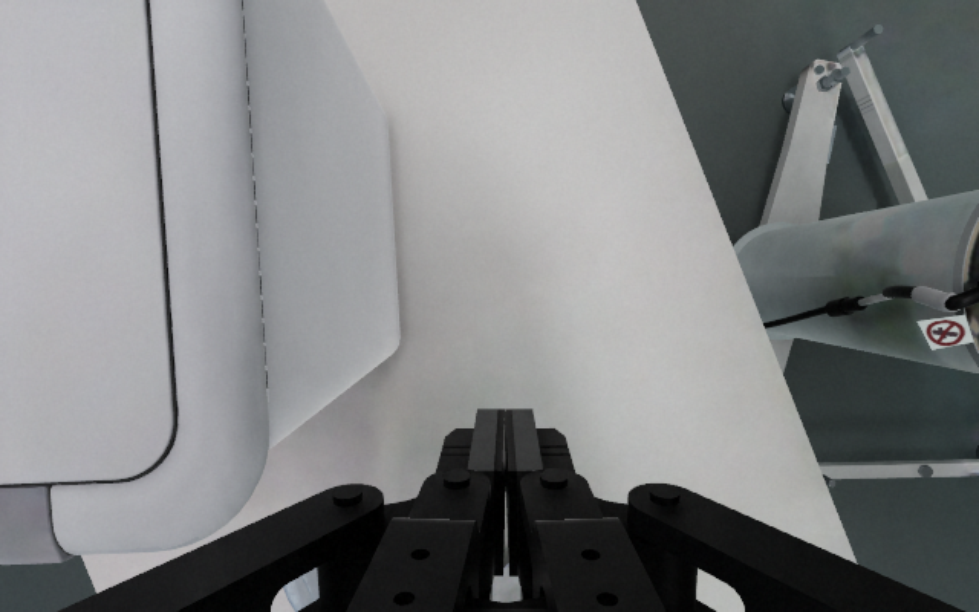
[request] Aligning with pixel 227,42. Lateral correction? Vertical correction? [cm] Just the number. Count left and up as positive.
[reply] (8.1, 10.4)
[request] How should the TCP move vertically in its camera image, up or down, to point straight at pixel 152,130?
[reply] up
[request] Identify whether pixel 237,415 is left or right of the gripper in the image.
[reply] left
[request] lateral offset of pixel 152,130 from the gripper fingers? [cm] Just the number. Positive means left.
[reply] 10.0
